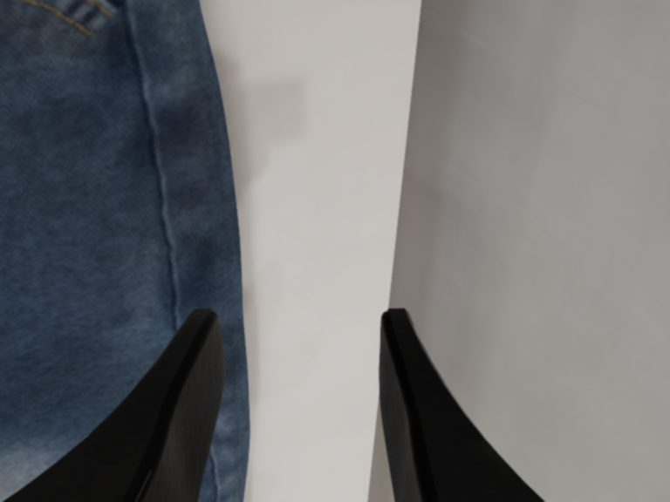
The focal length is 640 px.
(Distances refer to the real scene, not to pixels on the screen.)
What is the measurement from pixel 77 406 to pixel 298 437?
0.144 m

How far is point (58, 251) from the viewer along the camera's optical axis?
0.558 feet

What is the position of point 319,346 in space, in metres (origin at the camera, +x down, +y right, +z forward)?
(0.045, -0.007, 0.299)

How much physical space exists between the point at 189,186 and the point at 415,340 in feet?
0.281

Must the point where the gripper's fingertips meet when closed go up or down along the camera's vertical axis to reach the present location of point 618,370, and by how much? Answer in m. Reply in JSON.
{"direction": "down", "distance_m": 0.030}

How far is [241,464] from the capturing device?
271 mm

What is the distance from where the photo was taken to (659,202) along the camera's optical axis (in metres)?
0.228

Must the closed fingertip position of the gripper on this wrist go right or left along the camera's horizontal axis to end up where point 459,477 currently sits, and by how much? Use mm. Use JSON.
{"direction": "right", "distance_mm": 27}

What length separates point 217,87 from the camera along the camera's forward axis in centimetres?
16.8

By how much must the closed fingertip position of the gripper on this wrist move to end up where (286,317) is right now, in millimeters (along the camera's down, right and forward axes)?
(6, -13, 121)

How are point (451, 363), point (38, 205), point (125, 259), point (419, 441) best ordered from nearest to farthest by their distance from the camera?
point (419, 441), point (38, 205), point (125, 259), point (451, 363)

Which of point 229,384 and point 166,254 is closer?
point 166,254

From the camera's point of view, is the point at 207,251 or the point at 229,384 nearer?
the point at 207,251

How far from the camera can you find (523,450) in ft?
1.224

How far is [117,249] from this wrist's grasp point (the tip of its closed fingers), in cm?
6.3

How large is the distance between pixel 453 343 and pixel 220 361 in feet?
0.883

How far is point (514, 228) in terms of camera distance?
30.2cm

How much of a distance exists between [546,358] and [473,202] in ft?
0.283

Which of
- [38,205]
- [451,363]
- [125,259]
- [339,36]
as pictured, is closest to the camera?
[38,205]

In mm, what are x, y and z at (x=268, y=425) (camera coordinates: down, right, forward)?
(86, -33, 313)

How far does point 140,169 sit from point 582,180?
17.3cm

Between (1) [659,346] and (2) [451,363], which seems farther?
(2) [451,363]

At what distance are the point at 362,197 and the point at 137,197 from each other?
0.105 meters

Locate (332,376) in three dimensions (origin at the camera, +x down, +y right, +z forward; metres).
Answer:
(0.063, -0.001, 0.320)

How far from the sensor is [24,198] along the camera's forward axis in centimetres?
15.8

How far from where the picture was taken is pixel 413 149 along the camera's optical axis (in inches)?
13.74

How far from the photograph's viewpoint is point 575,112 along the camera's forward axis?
9.63 inches
